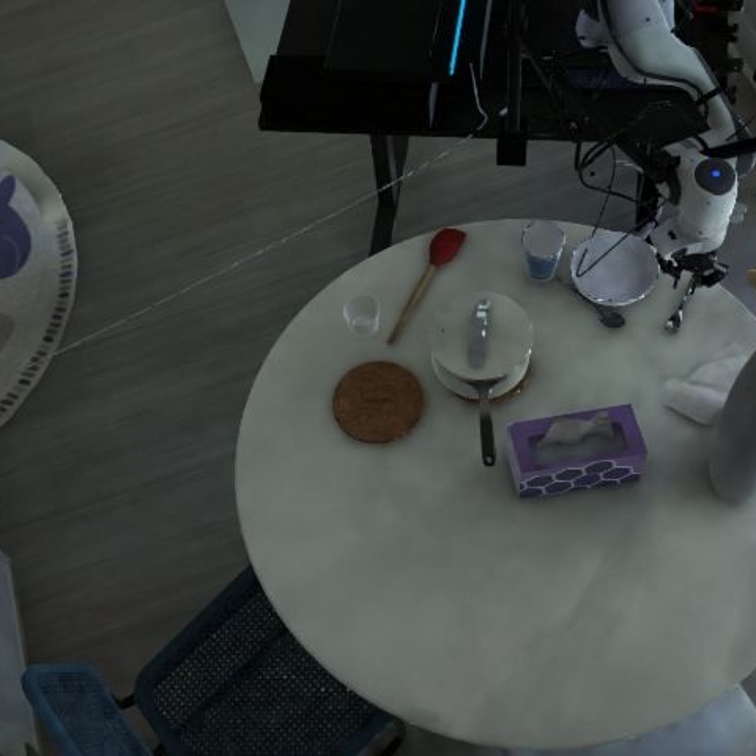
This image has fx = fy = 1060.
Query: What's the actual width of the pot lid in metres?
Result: 0.20
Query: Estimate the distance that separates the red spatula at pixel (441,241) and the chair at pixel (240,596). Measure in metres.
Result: 0.91
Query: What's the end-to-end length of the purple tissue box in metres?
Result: 0.25
